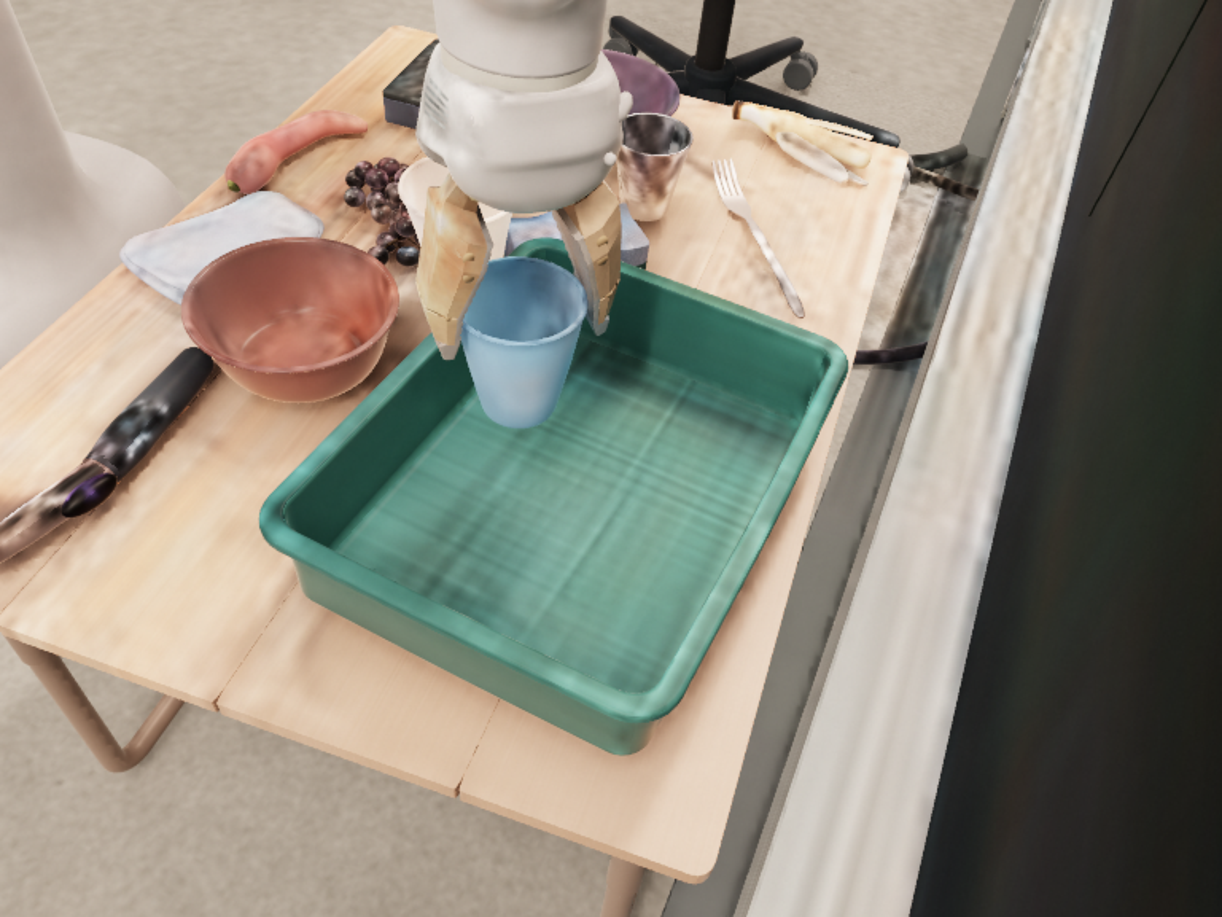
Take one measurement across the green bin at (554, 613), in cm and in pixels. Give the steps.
True size: about 26.2 cm
Edges: (386, 376), (753, 565)
Apparent size = sqrt((753 - 386)^2 + (565 - 376)^2) = 413 px
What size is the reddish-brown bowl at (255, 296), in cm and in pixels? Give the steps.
True size: about 14.5 cm
Edges: (181, 319), (394, 319)
Apparent size = 394 - 181 = 213 px
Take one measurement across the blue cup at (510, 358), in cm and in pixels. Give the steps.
True size: about 10.0 cm
Edges: (491, 418), (544, 260)
Apparent size = sqrt((544 - 491)^2 + (418 - 260)^2) = 167 px
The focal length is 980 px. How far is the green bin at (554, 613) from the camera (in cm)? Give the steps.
Depth = focal length * true size / apparent size = 980 * 26.2 / 413 = 62.2 cm
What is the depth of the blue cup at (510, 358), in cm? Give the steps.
Depth = focal length * true size / apparent size = 980 * 10.0 / 167 = 58.7 cm
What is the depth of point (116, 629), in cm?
58.7
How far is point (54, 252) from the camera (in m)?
1.03
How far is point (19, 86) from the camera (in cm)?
93.6
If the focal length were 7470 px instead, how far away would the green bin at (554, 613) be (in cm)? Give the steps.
Depth = focal length * true size / apparent size = 7470 * 26.2 / 413 = 473.9 cm
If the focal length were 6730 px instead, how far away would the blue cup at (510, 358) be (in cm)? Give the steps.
Depth = focal length * true size / apparent size = 6730 * 10.0 / 167 = 403.0 cm
